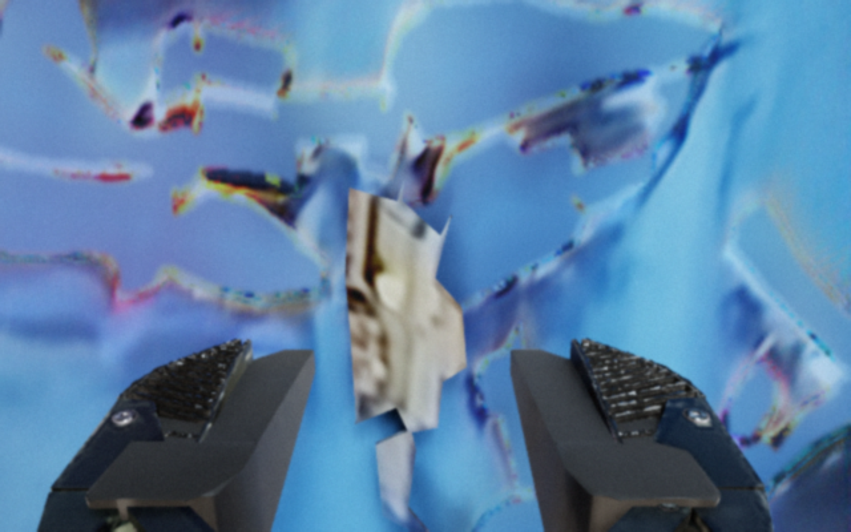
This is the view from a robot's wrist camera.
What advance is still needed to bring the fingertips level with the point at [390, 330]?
0.4 in
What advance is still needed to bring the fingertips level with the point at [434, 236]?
0.8 in
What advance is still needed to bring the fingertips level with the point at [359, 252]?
0.8 in
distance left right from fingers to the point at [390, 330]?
Left: 0.3 in
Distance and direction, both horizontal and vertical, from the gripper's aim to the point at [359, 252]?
Left: 0.7 in, up: 1.1 in
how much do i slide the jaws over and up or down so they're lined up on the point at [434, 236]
Right: 0.3 in, up: 1.3 in
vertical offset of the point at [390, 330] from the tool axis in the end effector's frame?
Up: 0.1 in
